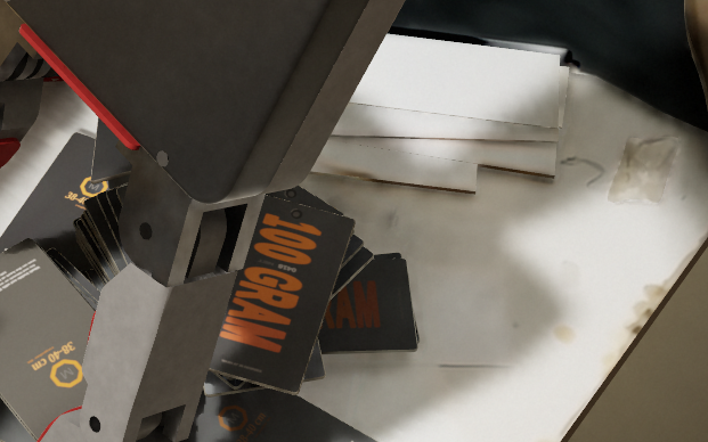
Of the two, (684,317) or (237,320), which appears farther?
(684,317)

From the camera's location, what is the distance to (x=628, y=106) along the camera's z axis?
31.27 inches

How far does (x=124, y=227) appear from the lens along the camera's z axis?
525mm

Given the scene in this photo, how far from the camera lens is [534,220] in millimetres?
748

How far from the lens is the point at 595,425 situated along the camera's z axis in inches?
60.58

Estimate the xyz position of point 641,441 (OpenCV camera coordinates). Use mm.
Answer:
(279, 214, 1531)

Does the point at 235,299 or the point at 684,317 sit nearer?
the point at 235,299

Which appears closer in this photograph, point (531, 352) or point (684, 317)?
point (531, 352)

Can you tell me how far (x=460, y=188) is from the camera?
29.67 inches

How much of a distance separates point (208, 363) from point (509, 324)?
7.72 inches

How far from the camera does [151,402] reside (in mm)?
545

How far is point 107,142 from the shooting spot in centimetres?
73.0

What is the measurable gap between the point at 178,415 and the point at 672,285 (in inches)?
10.65

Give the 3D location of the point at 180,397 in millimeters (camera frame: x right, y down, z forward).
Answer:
(-61, 62, 557)

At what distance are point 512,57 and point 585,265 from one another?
12.0 cm

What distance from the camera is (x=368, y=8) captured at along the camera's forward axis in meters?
0.474

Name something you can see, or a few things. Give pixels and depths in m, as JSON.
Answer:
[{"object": "dark grey card", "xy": [306, 199], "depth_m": 0.680}]

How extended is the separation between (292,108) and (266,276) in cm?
18.0
